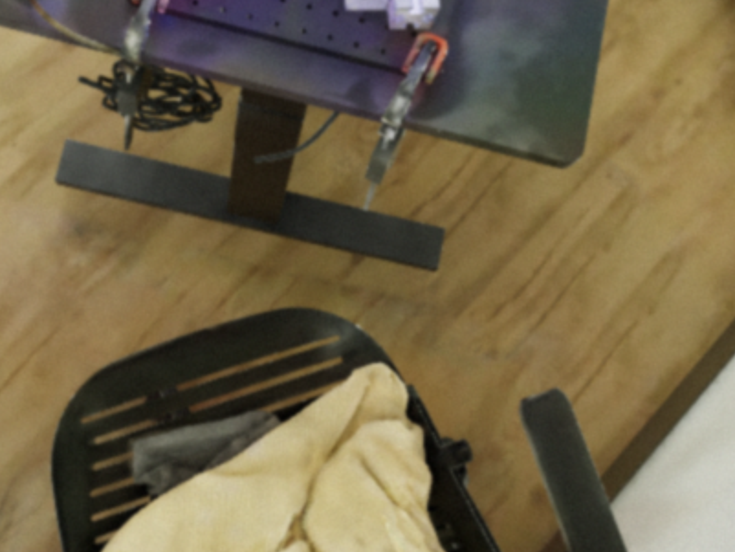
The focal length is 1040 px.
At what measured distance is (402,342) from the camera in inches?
67.01

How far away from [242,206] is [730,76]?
0.95m

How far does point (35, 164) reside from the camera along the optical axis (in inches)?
66.26

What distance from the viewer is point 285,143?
1.31 m

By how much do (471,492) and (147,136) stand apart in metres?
0.79

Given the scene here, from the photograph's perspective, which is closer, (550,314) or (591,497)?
(591,497)

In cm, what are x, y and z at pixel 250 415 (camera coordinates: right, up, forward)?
(-13.1, -15.6, 115.5)

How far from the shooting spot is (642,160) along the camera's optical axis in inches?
72.85

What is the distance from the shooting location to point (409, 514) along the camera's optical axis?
3.722 feet

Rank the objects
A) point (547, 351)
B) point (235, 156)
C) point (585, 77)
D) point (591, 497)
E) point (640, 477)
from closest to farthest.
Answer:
point (591, 497) < point (585, 77) < point (235, 156) < point (640, 477) < point (547, 351)

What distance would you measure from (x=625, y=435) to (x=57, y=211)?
1.00 metres

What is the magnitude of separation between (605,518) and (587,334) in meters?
0.84

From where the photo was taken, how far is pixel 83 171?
1.60 m

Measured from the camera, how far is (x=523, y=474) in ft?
5.50

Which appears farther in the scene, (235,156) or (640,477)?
(640,477)

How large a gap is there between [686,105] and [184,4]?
3.892 ft

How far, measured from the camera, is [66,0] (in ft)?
3.15

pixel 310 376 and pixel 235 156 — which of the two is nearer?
pixel 310 376

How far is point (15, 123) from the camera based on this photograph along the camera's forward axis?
5.560 ft

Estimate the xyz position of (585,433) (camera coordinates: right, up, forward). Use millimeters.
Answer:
(360, -261, 1711)

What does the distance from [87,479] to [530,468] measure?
0.81 metres

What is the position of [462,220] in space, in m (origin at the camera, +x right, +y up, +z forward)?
(0.161, 0.092, 1.771)

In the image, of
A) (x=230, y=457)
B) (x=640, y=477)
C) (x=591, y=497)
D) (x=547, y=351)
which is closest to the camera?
(x=591, y=497)
